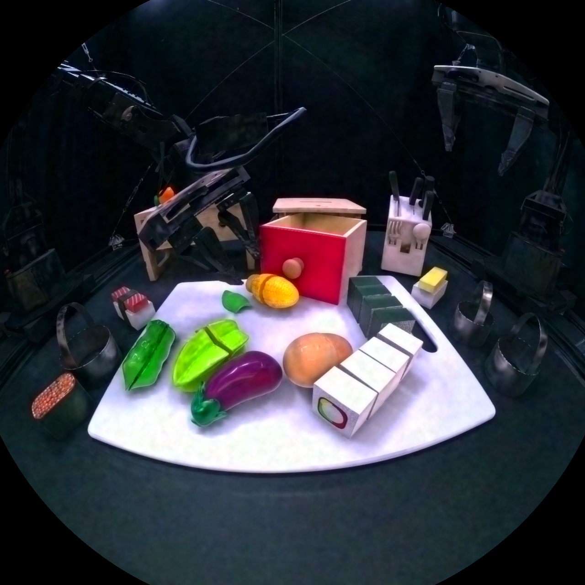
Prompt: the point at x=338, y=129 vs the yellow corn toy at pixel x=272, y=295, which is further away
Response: The point at x=338, y=129

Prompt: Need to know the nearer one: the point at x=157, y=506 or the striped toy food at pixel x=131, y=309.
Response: The point at x=157, y=506

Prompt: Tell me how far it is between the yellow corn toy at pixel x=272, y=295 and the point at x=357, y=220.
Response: 188 millimeters

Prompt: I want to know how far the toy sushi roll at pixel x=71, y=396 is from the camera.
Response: 111 millimeters

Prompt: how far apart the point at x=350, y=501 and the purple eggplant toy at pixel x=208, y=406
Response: 114 millimeters

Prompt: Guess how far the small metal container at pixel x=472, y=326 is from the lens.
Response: 194 millimeters

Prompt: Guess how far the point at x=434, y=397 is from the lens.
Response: 149 millimeters

